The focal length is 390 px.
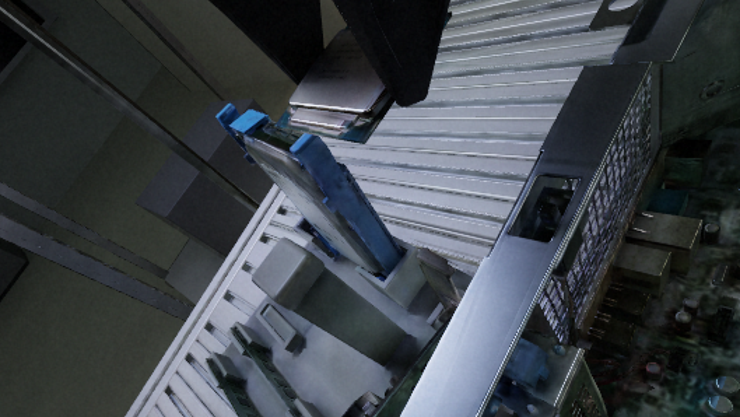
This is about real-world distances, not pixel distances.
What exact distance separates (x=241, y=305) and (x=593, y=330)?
1.097ft

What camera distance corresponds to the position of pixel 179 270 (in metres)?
1.567

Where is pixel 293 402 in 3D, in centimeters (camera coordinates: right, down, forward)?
(-6.0, 14.8, 27.8)

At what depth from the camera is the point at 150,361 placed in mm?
1477

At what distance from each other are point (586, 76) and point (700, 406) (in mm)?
164

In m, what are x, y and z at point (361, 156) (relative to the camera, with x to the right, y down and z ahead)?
(-0.014, -0.057, 0.445)

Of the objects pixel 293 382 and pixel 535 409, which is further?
pixel 293 382

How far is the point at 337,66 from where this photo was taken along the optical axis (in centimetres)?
14.1

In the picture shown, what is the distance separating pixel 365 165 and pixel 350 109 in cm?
32.6

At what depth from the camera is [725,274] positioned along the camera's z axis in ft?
0.706

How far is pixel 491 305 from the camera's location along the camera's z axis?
10.4 cm

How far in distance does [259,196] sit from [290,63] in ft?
3.769

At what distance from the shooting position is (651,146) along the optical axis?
0.223 m

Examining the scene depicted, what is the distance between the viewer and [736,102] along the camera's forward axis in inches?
8.56

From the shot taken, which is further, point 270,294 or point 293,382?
point 293,382

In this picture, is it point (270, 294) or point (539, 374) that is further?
point (270, 294)

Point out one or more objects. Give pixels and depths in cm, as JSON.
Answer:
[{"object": "silver cpu", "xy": [347, 79], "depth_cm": 13.4}, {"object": "hard drive", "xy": [311, 181], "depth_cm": 22.9}]

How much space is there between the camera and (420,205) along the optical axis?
37.6 cm
